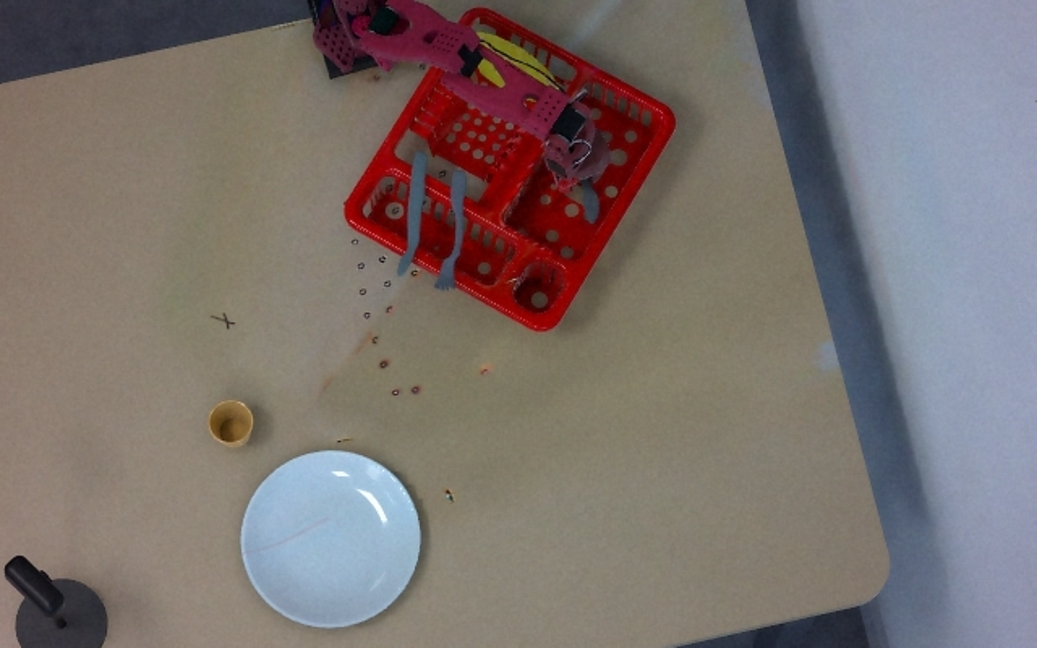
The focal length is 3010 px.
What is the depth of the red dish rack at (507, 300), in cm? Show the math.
Real span ≈ 27.6 cm
Edges: (406, 105), (615, 230)
Span in pixels = √((615 − 406)² + (230 − 105)²) = 244 px
Depth = focal length × real span / span in pixels = 3010 × 27.6 / 244 = 340.5 cm
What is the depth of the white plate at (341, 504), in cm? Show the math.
Real span ≈ 19.6 cm
Edges: (241, 539), (420, 539)
Span in pixels = 420 − 241 = 179 px
Depth = focal length × real span / span in pixels = 3010 × 19.6 / 179 = 329.6 cm
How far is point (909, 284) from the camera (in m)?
3.262
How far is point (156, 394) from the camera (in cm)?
336.7
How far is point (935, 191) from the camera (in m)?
3.019
